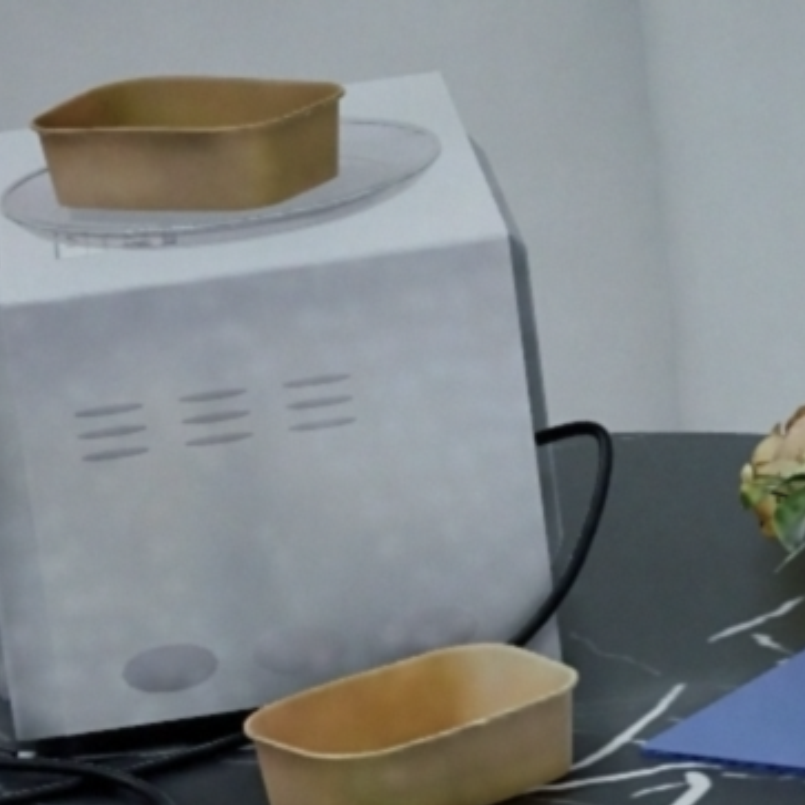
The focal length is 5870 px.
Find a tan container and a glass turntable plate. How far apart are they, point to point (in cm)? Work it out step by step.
Tan container: pixel (406, 715), depth ≈ 308.7 cm
Glass turntable plate: pixel (371, 143), depth ≈ 328.2 cm
Gap in the image plane ≈ 31.9 cm
Depth gap = 328.2 − 308.7 = 19.5 cm
Distance = √(gap in the image plane² + depth gap²) = √(31.9² + 19.5²) = 37.4 cm
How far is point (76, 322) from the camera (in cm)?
306.6
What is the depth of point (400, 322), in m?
3.085
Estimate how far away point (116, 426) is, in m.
3.085
